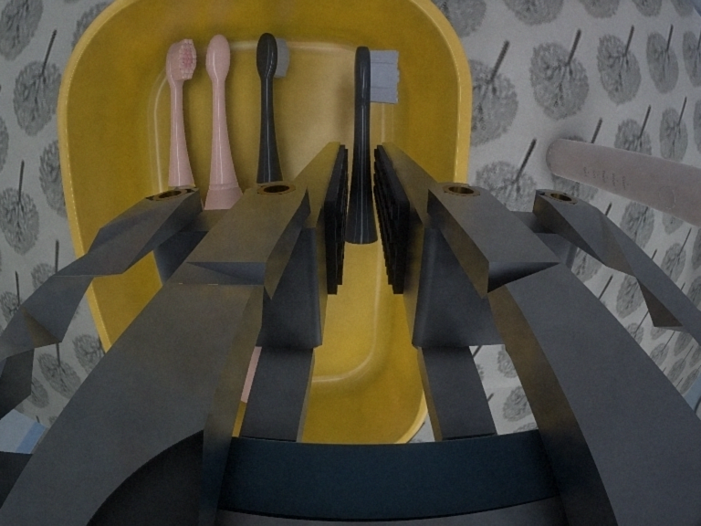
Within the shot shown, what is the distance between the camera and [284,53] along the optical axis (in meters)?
0.145

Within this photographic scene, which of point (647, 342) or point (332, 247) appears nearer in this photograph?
point (332, 247)

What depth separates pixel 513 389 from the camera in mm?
262

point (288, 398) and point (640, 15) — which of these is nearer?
point (288, 398)

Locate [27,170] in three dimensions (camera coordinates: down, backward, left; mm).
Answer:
(-62, -155, 216)

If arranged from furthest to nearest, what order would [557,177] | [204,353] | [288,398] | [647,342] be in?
[647,342] > [557,177] > [288,398] > [204,353]

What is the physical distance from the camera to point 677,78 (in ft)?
0.549

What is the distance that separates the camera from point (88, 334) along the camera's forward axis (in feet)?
0.673

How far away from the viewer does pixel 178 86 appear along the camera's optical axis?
5.54 inches

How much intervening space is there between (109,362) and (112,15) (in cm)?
13.9

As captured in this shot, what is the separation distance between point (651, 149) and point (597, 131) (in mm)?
68

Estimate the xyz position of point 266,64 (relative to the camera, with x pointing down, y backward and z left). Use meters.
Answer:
(-0.092, -0.140, 0.039)

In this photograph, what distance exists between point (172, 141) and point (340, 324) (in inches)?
5.68

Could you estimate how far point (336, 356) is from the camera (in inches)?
8.85

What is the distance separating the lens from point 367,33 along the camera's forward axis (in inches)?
5.59

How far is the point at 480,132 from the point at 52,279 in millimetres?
200

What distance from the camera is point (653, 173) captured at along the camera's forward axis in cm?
10.6

